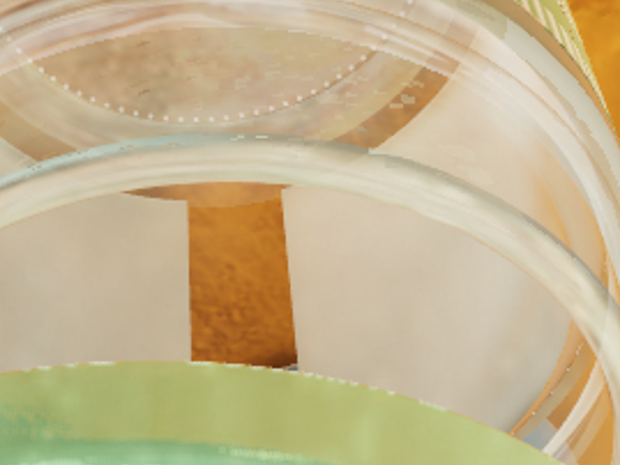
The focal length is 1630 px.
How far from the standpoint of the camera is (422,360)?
0.205 meters

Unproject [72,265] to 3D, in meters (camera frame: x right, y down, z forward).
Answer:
(-0.033, 0.005, 0.226)

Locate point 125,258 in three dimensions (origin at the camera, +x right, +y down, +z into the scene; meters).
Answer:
(-0.026, 0.004, 0.231)

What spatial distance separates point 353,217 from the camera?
233mm

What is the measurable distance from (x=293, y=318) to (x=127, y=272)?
0.025m

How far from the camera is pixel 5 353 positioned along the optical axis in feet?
0.672

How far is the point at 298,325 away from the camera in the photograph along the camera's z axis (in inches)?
8.72

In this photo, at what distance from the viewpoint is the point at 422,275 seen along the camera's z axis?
0.707ft

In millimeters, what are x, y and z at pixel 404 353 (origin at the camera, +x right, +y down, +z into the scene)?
(12, 15, 208)

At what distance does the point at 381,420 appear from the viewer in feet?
0.325

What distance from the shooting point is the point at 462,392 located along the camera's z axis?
19.7cm

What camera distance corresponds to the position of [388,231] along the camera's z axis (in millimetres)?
226

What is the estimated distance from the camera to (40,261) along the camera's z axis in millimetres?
222
